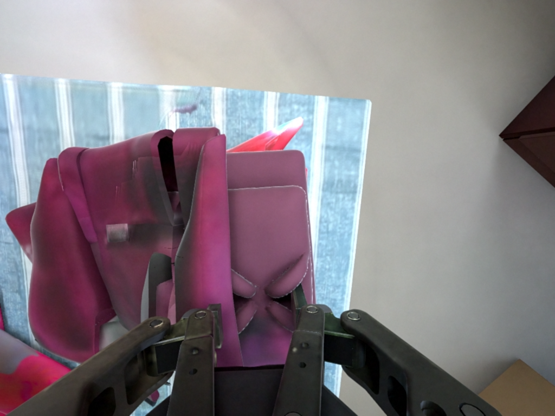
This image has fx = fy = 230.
The camera's distance to the surface at (247, 374) comes out to 7.9 cm.
Of the surface at (436, 408) and the surface at (173, 293), the camera is closer to the surface at (436, 408).
Depth comparison of the surface at (122, 261) and the surface at (289, 388): the farther is the surface at (122, 261).
From the lens, the surface at (144, 330) is about 9.9 cm away.
The surface at (142, 150) is at a depth of 13.7 cm.
Going straight from the surface at (142, 150) to the surface at (247, 374) covers 12.9 cm.
